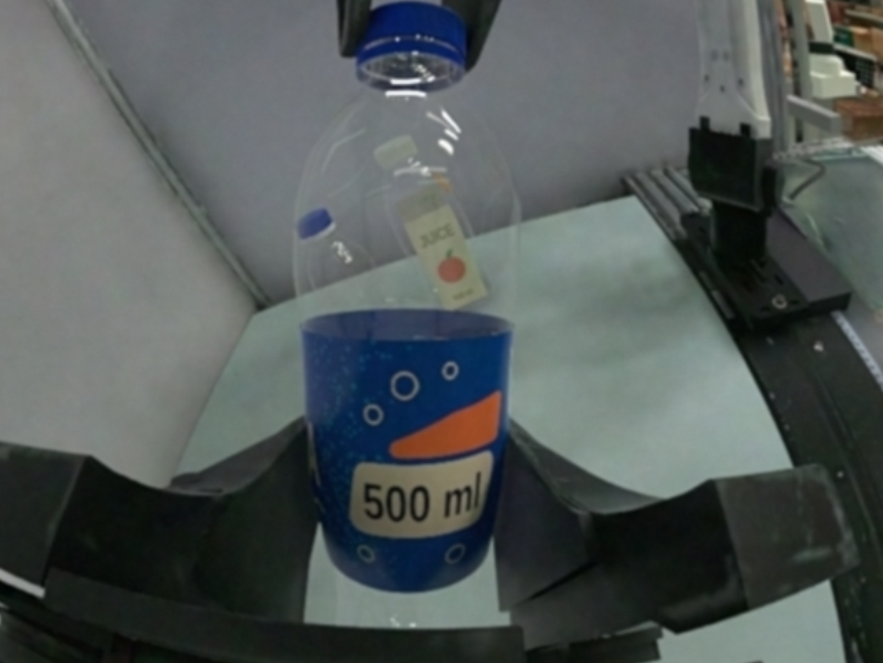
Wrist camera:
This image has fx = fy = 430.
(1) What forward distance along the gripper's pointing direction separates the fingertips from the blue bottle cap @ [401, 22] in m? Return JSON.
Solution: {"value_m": 0.039}
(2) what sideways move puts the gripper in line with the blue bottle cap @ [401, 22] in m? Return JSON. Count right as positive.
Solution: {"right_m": -0.001}
